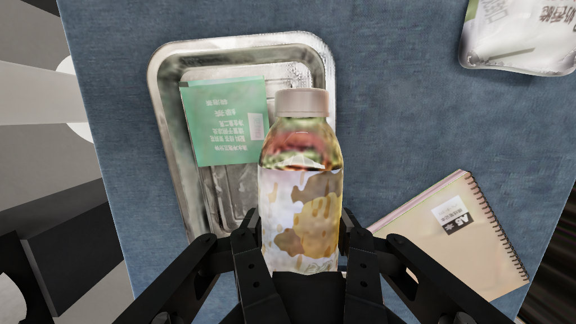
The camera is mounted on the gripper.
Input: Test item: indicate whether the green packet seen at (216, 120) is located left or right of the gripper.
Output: The answer is left.
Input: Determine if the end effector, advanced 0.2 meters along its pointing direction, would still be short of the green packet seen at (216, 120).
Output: no
